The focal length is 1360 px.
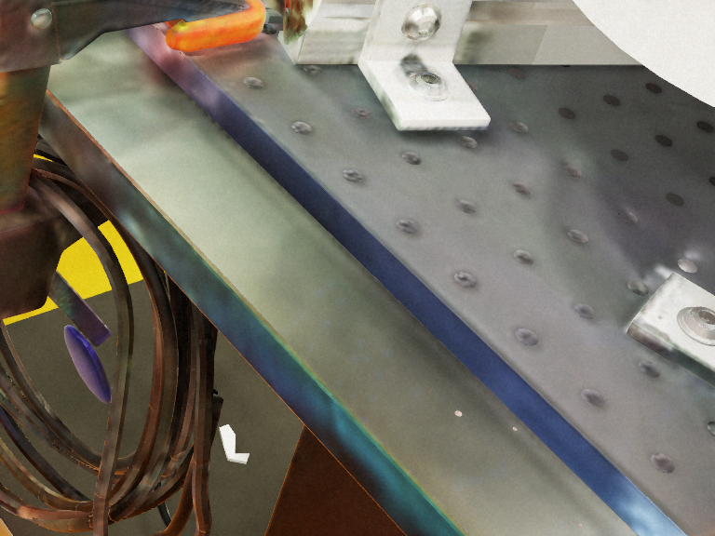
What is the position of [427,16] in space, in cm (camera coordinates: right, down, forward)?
(2.3, -8.3, 44.6)

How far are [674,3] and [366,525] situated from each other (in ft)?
0.706

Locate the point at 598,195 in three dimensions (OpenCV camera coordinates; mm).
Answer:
(78, -23, 440)

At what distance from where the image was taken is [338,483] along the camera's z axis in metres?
0.495

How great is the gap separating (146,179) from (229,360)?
103.7 cm

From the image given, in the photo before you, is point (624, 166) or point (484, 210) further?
point (624, 166)

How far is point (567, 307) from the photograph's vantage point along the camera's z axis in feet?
1.281

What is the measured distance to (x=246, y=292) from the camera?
1.236 ft

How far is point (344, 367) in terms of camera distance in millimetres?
364

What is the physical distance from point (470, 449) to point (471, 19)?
7.21 inches

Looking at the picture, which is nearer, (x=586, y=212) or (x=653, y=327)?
(x=653, y=327)

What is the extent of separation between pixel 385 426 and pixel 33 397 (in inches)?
9.66

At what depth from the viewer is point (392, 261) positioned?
389 millimetres

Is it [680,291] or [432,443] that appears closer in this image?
[432,443]

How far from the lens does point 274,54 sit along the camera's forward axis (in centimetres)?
45.3

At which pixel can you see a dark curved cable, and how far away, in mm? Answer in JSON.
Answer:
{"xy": [117, 285], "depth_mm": 448}

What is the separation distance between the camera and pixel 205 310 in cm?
38.9

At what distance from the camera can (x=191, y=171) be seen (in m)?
0.412
